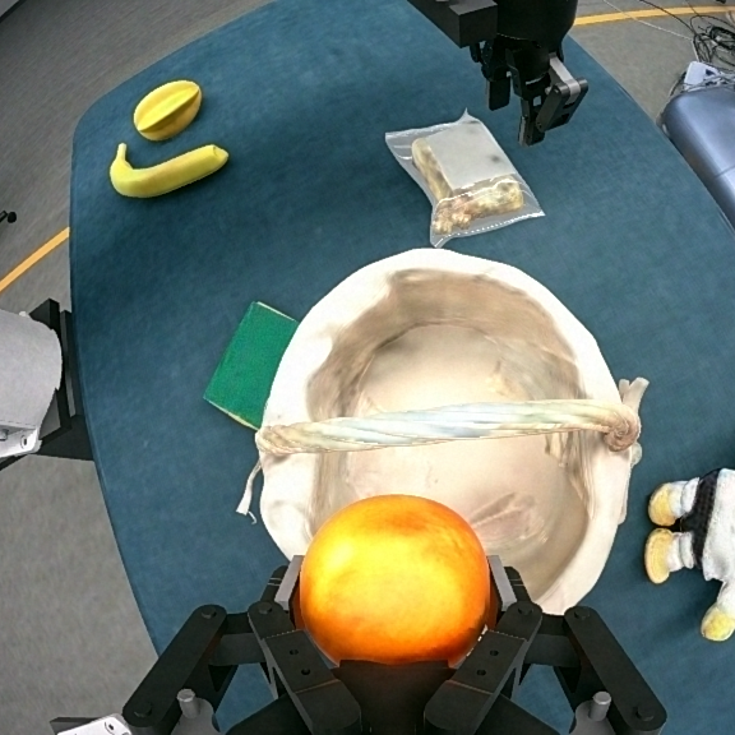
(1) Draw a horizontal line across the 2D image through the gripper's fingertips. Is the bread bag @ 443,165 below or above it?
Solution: Above.
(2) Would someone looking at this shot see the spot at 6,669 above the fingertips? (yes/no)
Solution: No.
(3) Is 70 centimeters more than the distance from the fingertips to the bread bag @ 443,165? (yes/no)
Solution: Yes.
